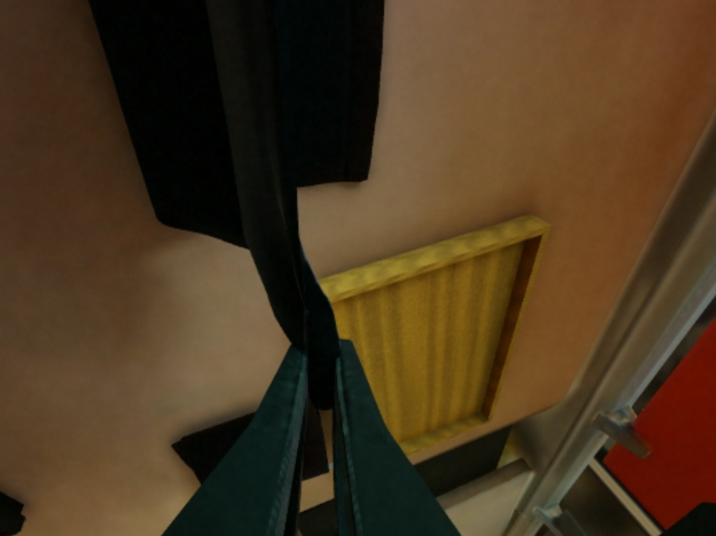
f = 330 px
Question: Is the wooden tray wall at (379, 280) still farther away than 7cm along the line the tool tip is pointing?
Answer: Yes.

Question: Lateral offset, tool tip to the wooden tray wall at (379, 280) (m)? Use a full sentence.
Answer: In the left-right direction, the wooden tray wall at (379, 280) is displaced from the claw by 0.049m right.

